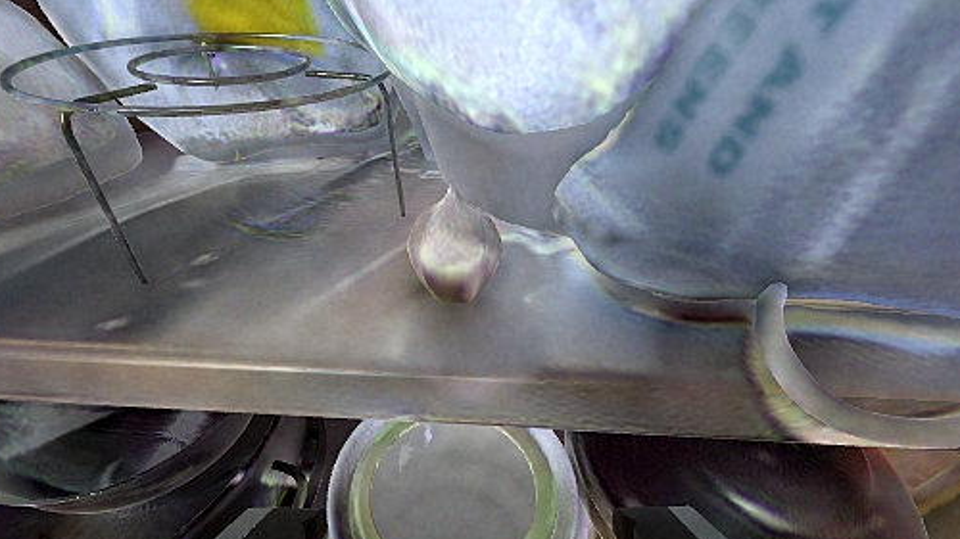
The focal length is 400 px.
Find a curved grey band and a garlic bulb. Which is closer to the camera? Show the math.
Curved grey band: at (926, 434), depth ~ 10.5 cm
Garlic bulb: at (448, 265), depth ~ 15.1 cm
Depths: 10.5 < 15.1
Closer: curved grey band
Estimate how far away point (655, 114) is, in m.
0.129
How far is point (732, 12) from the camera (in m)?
0.109
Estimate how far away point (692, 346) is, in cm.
15.8
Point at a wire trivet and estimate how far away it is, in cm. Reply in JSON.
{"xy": [217, 81], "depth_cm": 16.0}
